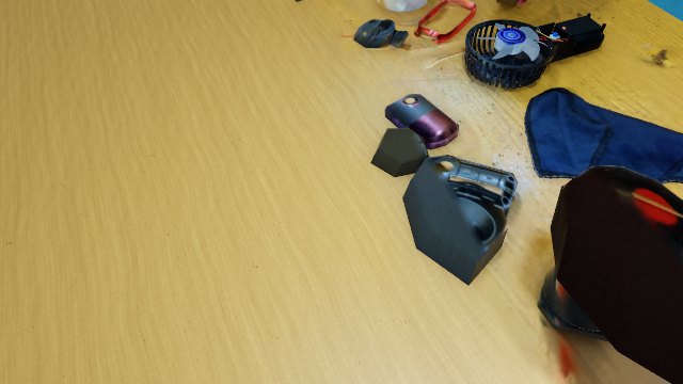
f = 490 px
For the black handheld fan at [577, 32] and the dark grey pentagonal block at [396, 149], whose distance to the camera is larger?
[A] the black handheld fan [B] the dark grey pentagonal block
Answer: [A] the black handheld fan
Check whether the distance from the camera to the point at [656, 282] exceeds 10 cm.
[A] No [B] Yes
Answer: [B] Yes
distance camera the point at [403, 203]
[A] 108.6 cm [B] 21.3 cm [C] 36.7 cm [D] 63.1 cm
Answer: [C] 36.7 cm
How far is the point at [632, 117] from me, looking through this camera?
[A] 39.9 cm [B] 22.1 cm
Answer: [A] 39.9 cm
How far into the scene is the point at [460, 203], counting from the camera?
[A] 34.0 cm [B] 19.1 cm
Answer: [A] 34.0 cm
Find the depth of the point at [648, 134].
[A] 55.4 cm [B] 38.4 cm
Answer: [B] 38.4 cm
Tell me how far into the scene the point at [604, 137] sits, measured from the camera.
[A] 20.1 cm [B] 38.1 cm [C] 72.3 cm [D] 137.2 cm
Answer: [B] 38.1 cm
